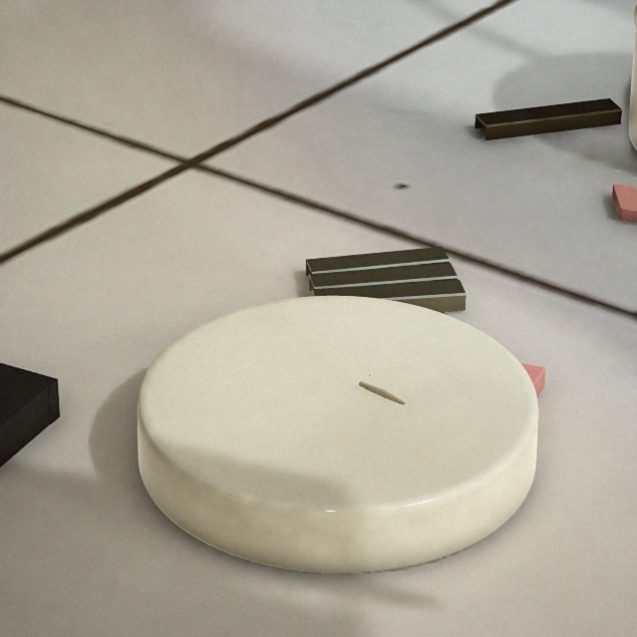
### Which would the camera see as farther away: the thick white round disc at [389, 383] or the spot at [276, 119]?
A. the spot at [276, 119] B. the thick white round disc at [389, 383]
A.

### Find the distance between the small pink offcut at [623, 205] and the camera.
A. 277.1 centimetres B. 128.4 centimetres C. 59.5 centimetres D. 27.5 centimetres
C.

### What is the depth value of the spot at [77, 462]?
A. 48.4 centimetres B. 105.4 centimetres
A.

